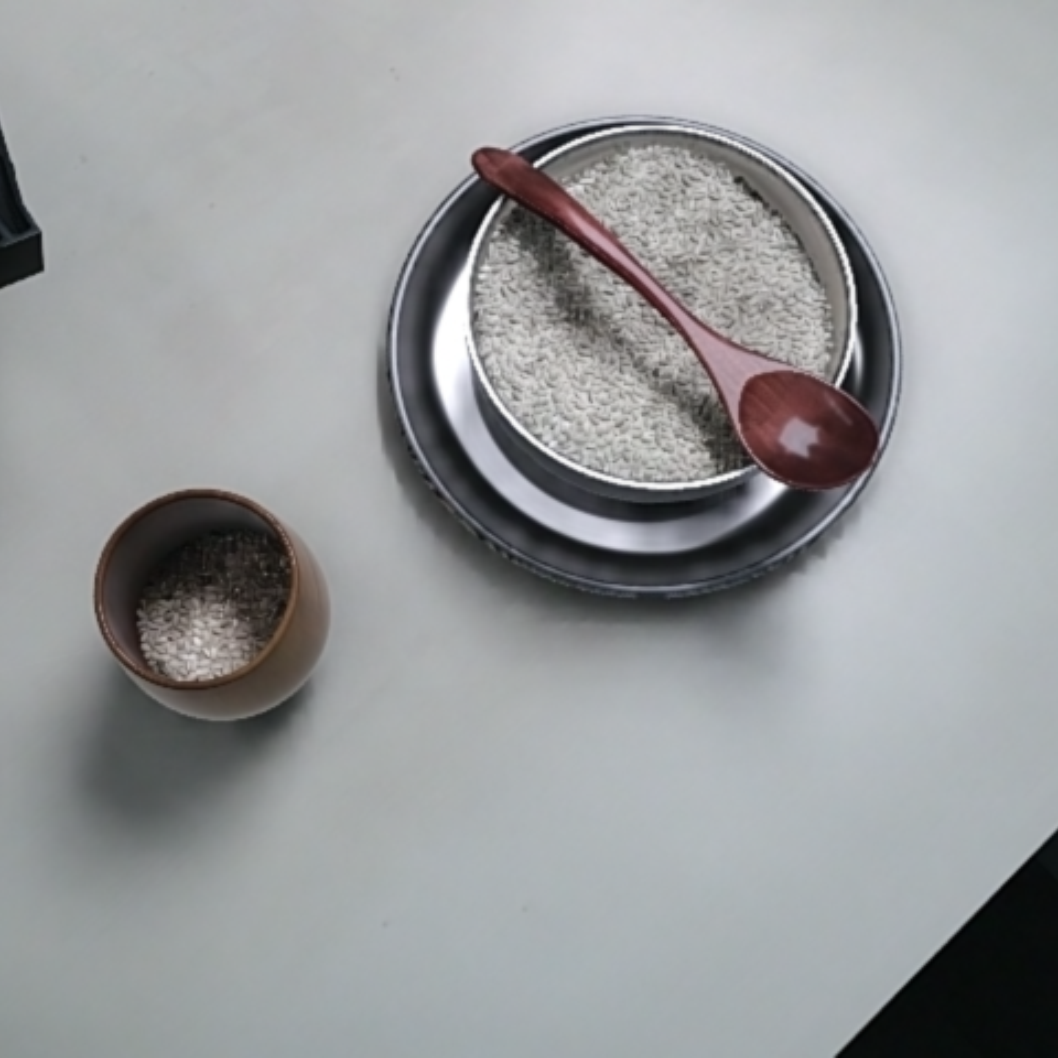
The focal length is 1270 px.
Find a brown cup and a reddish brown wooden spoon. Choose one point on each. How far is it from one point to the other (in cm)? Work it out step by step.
Brown cup: at (192, 589), depth ≈ 45.2 cm
Reddish brown wooden spoon: at (803, 413), depth ≈ 42.5 cm
Difference in the image plane ≈ 21.9 cm
Depth difference = 45.2 - 42.5 = 2.7 cm
Distance = √(difference in the image plane² + depth difference²) = √(21.9² + 2.7²) = 22.1 cm
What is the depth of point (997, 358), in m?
0.506
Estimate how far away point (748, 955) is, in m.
0.450
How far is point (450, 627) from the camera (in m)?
0.480
